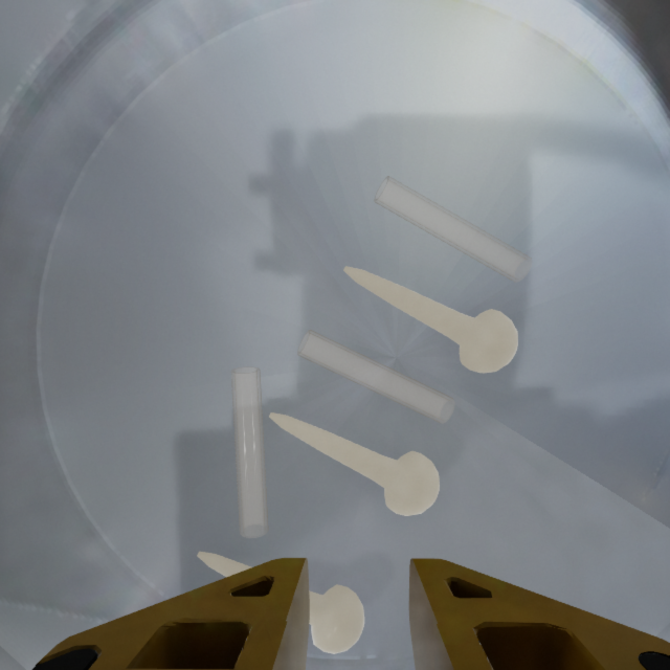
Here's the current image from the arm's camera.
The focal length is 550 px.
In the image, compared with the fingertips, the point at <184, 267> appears higher.
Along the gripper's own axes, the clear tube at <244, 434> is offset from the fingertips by 25mm left, 1mm up and 43mm forward.
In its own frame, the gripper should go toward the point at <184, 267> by 39mm left and 38mm up.
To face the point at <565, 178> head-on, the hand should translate 53mm right and 56mm up.
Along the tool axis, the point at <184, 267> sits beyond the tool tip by 55mm.
